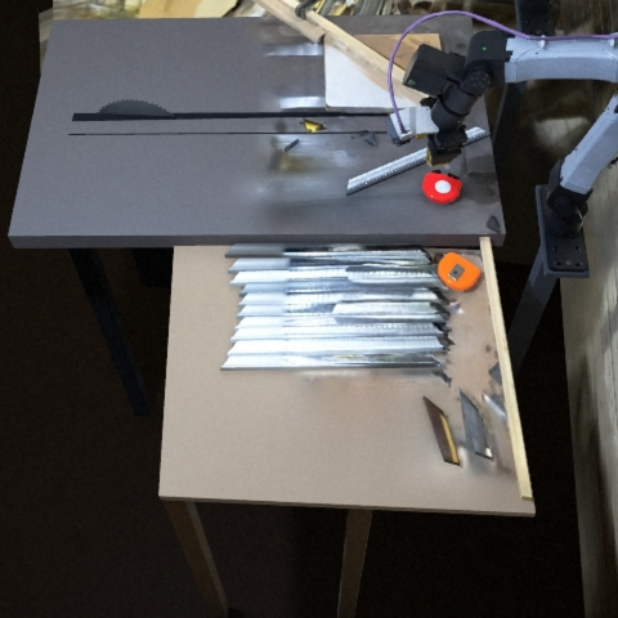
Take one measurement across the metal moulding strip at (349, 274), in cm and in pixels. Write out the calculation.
Real span ≈ 37.8 cm
Opposite edges: (233, 279), (432, 271)
Span in the image = √((432 - 233)² + (279 - 271)²) = 199 px
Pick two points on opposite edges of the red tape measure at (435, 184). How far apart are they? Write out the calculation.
Real span ≈ 7.3 cm
Opposite edges: (423, 180), (458, 193)
Span in the image = √((458 - 423)² + (193 - 180)²) = 37 px
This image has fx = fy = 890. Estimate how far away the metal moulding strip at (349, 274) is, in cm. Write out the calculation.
Distance from the camera = focal length × real span / span in the image = 890 × 37.8 / 199 = 169.1 cm
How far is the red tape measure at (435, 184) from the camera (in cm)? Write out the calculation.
Distance from the camera = focal length × real span / span in the image = 890 × 7.3 / 37 = 175.6 cm
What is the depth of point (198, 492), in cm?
146.9
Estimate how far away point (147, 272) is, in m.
2.04
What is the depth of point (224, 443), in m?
1.51
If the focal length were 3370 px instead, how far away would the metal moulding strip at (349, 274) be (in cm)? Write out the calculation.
Distance from the camera = focal length × real span / span in the image = 3370 × 37.8 / 199 = 640.1 cm
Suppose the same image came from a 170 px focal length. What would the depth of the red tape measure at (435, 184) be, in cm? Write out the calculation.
Distance from the camera = focal length × real span / span in the image = 170 × 7.3 / 37 = 33.5 cm
